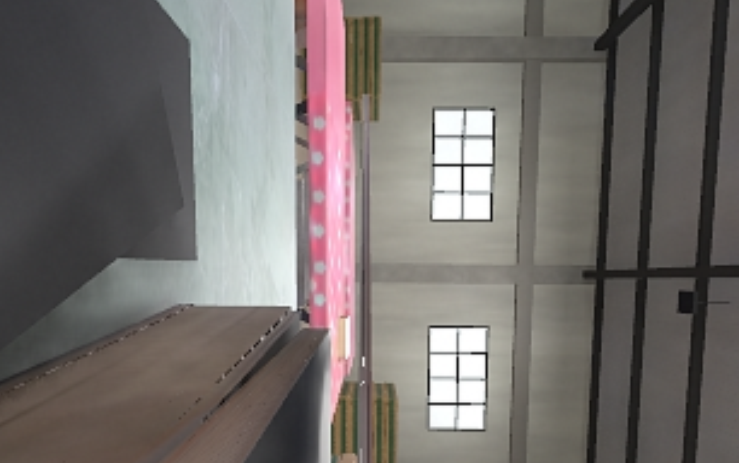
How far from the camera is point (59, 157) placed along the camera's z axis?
26.8 centimetres

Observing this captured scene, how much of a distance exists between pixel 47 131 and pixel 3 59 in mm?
37

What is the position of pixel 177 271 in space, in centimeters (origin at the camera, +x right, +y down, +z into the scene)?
(-21.8, 5.4, 51.3)

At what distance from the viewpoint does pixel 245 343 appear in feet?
1.126

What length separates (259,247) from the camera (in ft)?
2.934

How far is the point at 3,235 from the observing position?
0.220m

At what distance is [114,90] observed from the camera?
1.098 feet

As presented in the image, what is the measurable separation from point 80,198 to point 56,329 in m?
0.100

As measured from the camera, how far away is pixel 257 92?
3.036ft

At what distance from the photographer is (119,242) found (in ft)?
1.053

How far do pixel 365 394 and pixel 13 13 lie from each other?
0.250 m

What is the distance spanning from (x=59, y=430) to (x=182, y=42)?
0.476 metres

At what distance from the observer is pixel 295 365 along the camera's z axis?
33.4cm

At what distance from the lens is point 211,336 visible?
1.198ft

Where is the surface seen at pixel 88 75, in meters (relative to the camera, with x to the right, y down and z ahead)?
(-0.174, -0.087, 0.305)

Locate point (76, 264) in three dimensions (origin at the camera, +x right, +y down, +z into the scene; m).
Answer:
(-0.175, 0.024, 0.271)
